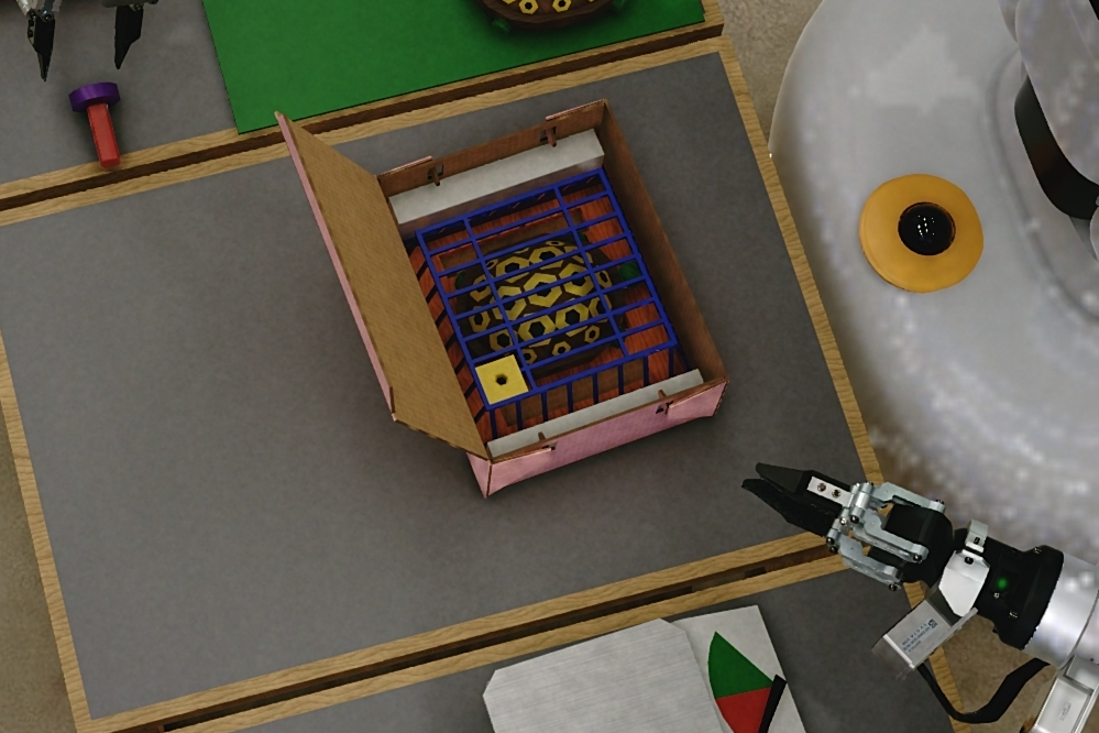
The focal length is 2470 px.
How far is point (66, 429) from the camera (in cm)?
184.2
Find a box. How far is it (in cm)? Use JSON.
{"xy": [380, 314], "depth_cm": 165.6}
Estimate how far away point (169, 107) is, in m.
1.928
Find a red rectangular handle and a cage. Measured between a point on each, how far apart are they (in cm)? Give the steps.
Red rectangular handle: at (102, 130), depth ~ 189.5 cm
Cage: at (493, 393), depth ~ 178.1 cm
Difference across the image ~ 35.7 cm
Depth difference = 189.5 - 178.1 = 11.4 cm
Total distance = sqrt(difference across the image**2 + depth difference**2) = sqrt(35.7**2 + 11.4**2) = 37.5 cm
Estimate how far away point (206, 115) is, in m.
1.926
